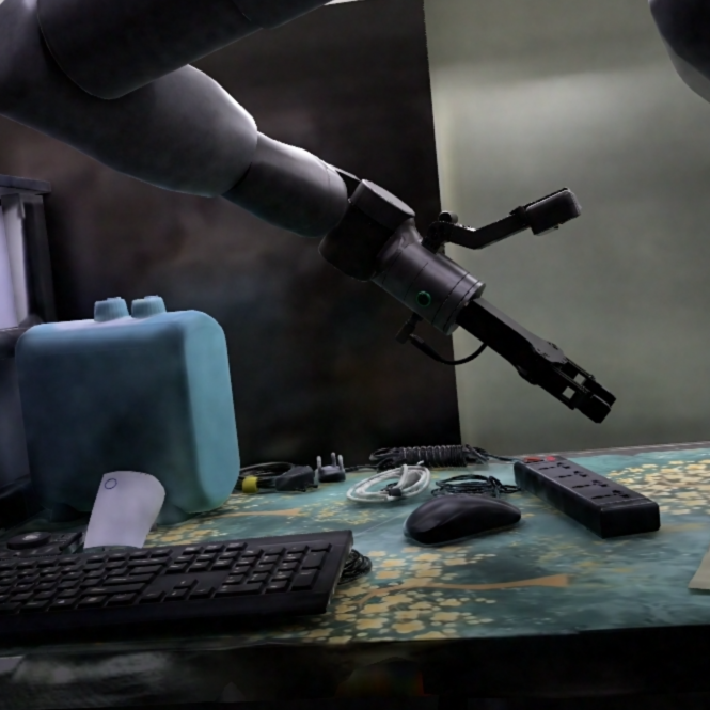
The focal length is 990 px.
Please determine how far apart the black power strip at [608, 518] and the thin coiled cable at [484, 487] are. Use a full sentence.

The direct distance between the black power strip at [608, 518] and the thin coiled cable at [484, 487] works out to 196 millimeters.

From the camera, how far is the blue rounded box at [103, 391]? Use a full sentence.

The blue rounded box at [103, 391] lies at roughly 1049 millimeters from the camera.

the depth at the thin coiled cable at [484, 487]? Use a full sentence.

Relative to the camera, the thin coiled cable at [484, 487] sits at a depth of 995 millimeters.

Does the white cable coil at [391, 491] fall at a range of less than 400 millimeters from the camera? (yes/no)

No

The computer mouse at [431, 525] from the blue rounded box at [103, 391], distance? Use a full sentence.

The real-world distance between the computer mouse at [431, 525] and the blue rounded box at [103, 391] is approximately 401 millimeters.

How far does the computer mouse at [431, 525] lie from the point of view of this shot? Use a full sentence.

Relative to the camera, the computer mouse at [431, 525] sits at a depth of 857 millimeters.

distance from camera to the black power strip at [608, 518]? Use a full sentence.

The distance from the camera to the black power strip at [608, 518] is 815 millimeters.

